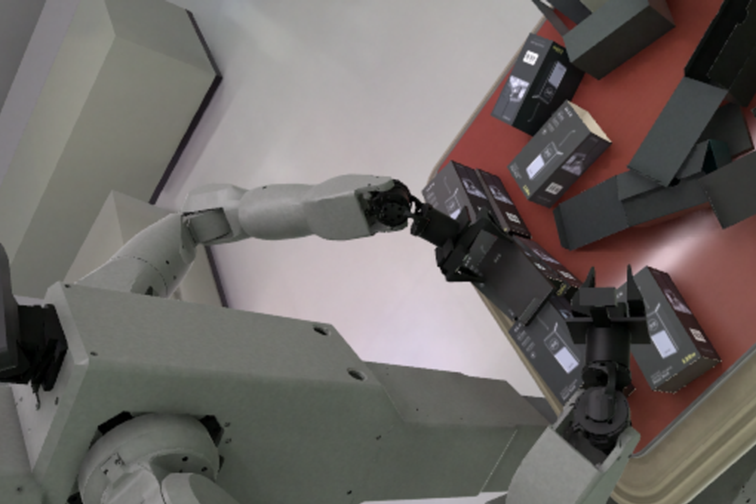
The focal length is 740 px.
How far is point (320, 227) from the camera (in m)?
1.31
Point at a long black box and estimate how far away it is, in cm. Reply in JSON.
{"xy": [621, 212], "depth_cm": 127.6}
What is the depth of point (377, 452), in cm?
113.3
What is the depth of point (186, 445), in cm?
86.1
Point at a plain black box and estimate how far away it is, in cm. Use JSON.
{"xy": [604, 54], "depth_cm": 138.2}
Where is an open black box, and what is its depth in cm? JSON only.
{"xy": [733, 37], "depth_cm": 113.4}
